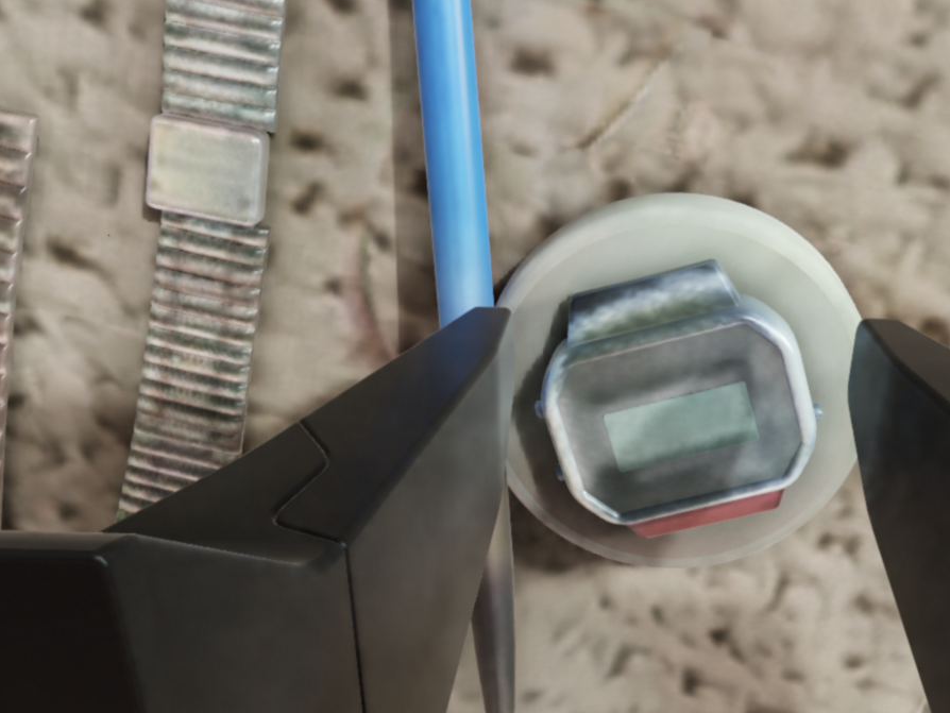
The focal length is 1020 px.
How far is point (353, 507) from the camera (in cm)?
6.5
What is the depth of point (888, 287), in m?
0.148
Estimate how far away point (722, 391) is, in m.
0.135
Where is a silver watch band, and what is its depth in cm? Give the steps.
Pixel: (215, 130)
Endpoints: (145, 193), (264, 204)
Size in the image = sqrt((264 - 145)**2 + (204 - 193)**2) = 120 px
Real size ~ 1.6 cm
Distance from the camera = focal length * real size / size in the image = 1020 * 1.6 / 120 = 13.6 cm
